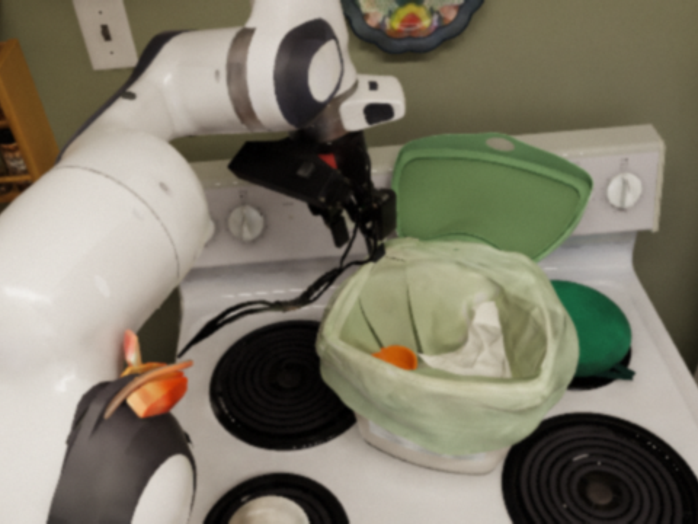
The container at (428, 281) appears at a camera distance of 930 millimetres.
Measured from the camera, the large coil stove burner at (602, 497) is 902 millimetres away.
The scene depth at point (307, 387) is 1057 millimetres.
In the comparison between point (61, 243) and point (564, 203), the closer to the camera is point (61, 243).
A string stretched from point (564, 203) to the large coil stove burner at (602, 497) would measure 382 millimetres.
Comparing point (70, 449) and point (464, 286), the more distant object is point (464, 286).
The real-world distance between point (74, 204) and the container at (428, 281) is approximately 579 millimetres.
